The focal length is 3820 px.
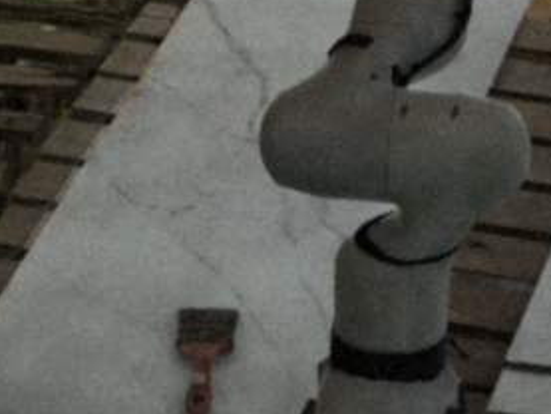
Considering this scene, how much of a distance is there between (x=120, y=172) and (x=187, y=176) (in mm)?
82

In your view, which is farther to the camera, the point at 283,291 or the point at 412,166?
the point at 283,291

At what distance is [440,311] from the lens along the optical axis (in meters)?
3.67

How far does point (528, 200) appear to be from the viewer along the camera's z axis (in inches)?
179.25

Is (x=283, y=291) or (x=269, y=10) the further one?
(x=269, y=10)

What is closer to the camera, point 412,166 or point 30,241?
point 412,166

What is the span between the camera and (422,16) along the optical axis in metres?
3.63

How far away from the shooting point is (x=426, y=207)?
358.4cm

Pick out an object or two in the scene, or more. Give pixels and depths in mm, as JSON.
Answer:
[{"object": "long white tile", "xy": [550, 407], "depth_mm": 4066}, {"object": "paintbrush", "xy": [215, 329], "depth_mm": 4254}]

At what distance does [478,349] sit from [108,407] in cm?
43.0

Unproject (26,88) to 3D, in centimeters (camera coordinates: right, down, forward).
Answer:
(-31.3, -14.9, 479.6)

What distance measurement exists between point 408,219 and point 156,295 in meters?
0.79

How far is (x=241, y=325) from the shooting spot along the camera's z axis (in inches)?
168.71

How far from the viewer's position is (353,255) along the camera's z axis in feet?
11.96

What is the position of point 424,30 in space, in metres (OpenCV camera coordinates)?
(0.142, -0.167, 3.629)

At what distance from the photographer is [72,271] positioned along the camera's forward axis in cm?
438.4

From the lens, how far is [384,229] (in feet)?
11.97

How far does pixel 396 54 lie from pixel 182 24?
1.33 metres
